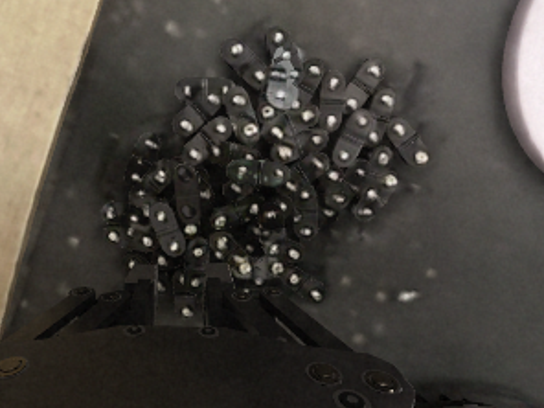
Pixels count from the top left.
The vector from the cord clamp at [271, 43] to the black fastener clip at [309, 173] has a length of 2.0 inches.
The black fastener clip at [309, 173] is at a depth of 6.2 inches.
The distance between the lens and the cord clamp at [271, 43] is 5.7 inches.
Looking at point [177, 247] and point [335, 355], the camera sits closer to point [335, 355].
